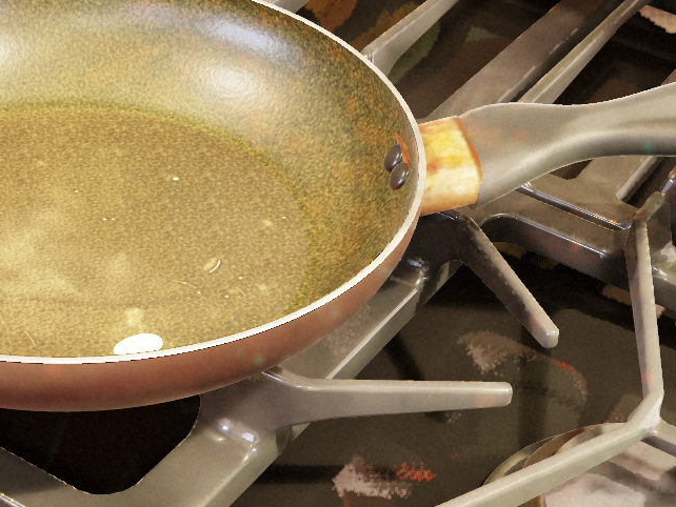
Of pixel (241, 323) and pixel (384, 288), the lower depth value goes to pixel (241, 323).
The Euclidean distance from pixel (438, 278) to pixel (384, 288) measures 2.1 cm.
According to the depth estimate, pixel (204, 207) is 46.5 cm from the camera.
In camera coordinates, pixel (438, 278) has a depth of 50.1 cm.
